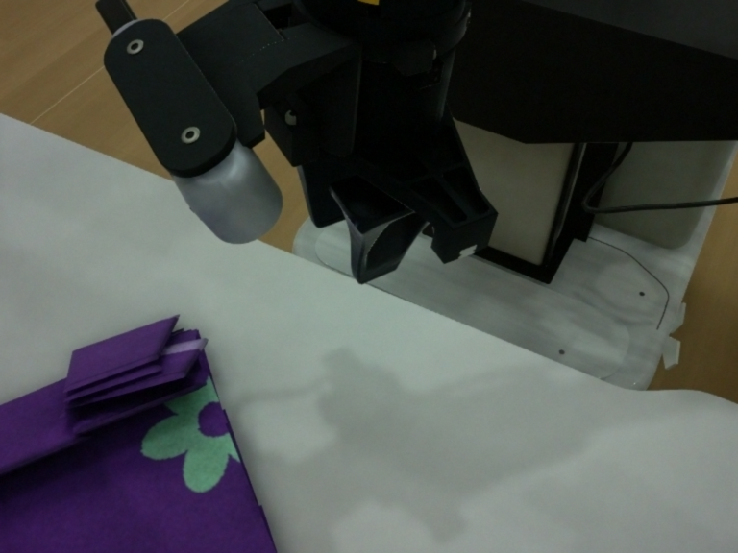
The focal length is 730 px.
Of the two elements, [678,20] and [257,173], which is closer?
[257,173]

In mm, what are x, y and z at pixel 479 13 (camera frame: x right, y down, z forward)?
(92, -219, 611)

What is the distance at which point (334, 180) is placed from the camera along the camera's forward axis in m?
0.350

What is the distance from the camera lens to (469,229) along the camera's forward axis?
257 millimetres

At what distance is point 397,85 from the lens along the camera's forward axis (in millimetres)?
253

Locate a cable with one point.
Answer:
(605,175)

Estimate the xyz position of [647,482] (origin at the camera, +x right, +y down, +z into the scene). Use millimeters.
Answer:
(182, 135, 481)

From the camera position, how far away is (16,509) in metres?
0.462

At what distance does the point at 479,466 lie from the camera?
0.488m

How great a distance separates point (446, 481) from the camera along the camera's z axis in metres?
0.482

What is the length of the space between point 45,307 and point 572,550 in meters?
0.424

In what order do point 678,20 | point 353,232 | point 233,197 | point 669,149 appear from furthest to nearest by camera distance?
point 669,149
point 678,20
point 353,232
point 233,197

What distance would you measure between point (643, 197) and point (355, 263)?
72.8cm

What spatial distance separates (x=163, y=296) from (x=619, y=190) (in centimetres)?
63.8

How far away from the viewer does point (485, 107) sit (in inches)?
28.81

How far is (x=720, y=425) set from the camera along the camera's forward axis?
1.662 ft

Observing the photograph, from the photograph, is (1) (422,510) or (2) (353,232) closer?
(2) (353,232)

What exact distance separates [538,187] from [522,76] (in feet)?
0.819
